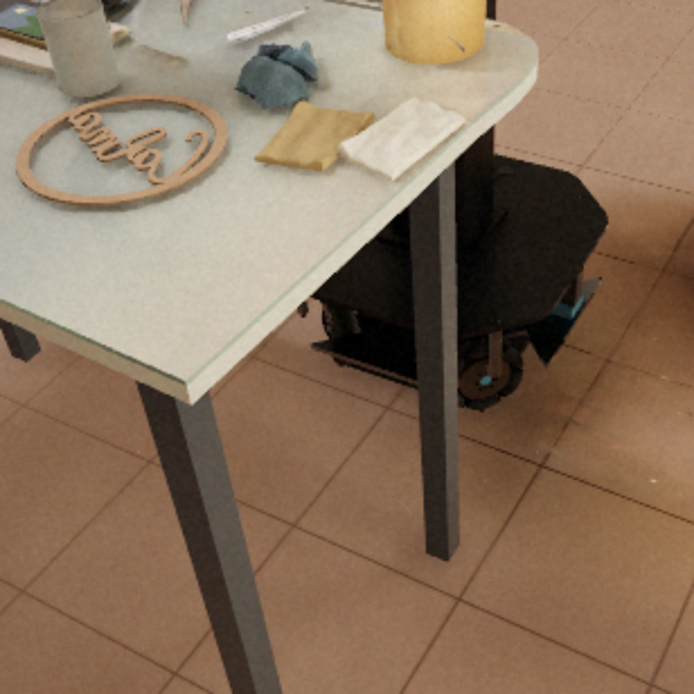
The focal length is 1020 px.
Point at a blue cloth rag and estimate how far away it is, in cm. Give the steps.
Position in the image: (285, 70)
Edge pixels: (239, 80), (319, 71)
Size in pixels = sqrt((319 - 239)^2 + (80 - 71)^2) = 81 px
True size: about 8.6 cm
Depth = focal length * true size / size in pixels = 1020 * 8.6 / 81 = 108.3 cm
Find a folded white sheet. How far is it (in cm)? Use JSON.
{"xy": [413, 116], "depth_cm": 99.3}
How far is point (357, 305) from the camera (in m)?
1.656
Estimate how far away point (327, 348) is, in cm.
176.4
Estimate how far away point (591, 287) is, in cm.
185.7
